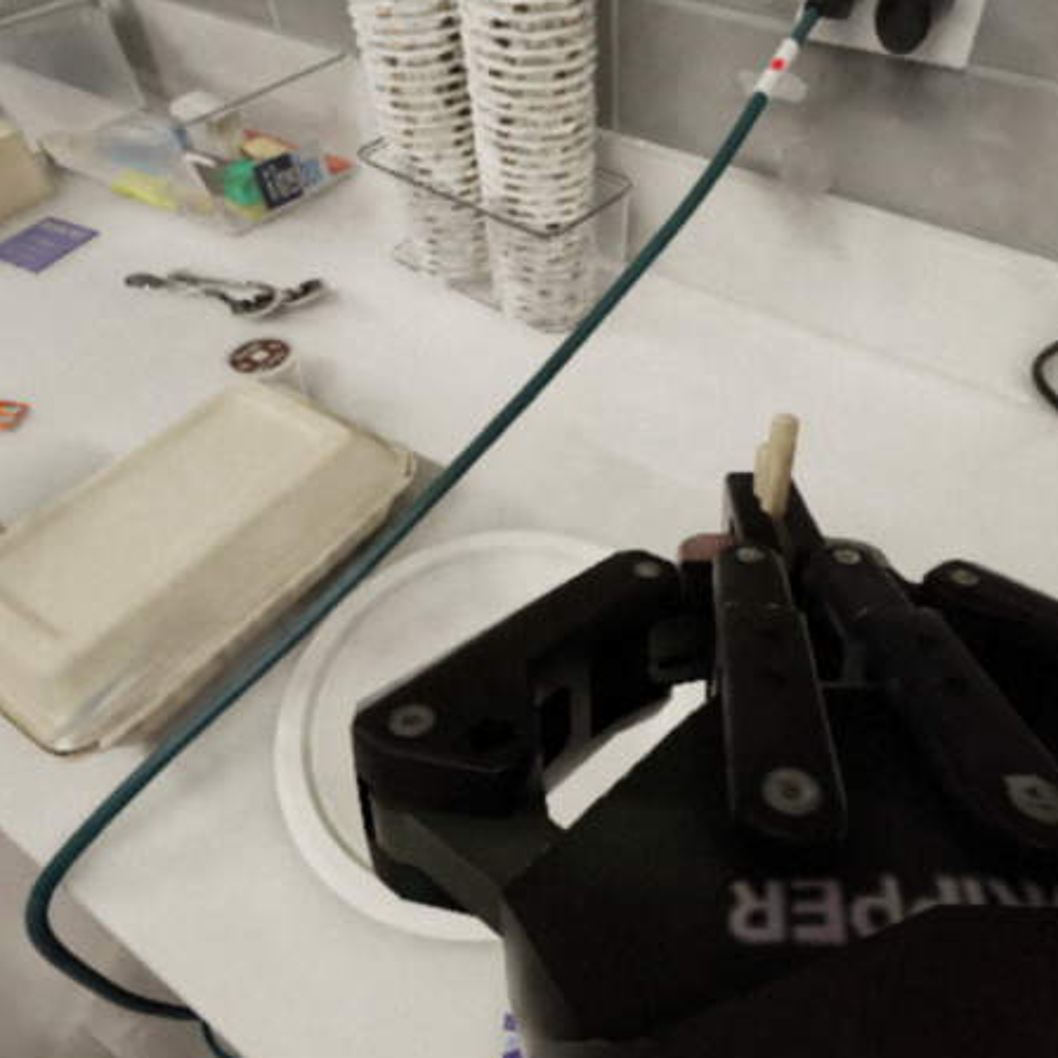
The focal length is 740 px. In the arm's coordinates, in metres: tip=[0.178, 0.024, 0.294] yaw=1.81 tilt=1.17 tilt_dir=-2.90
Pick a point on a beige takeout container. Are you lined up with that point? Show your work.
Beige takeout container: pixel (119, 638)
Where the gripper would land if lowered vertically: (684, 824)
Offset right in the picture ≈ -0.267 m
Offset up in the picture ≈ 0.068 m
Picture right, in the arm's axes = (cos(yaw), sin(yaw)) = (cos(1.81), sin(1.81)) = (-0.237, 0.972)
Picture up, in the arm's axes = (-sin(yaw), cos(yaw)) = (-0.972, -0.237)
Move = offset right × picture right + offset up × picture up = -0.267 × (-0.237, 0.972) + 0.068 × (-0.972, -0.237) = (-0.003, -0.276) m
Target = tip + move = (0.178, 0.024) + (-0.003, -0.276) = (0.175, -0.252) m
Length of the move = √((-0.003)² + (-0.276)²) = 0.276 m
Lined up (within 0.02 m)? 0.276 ≥ 0.02, so no
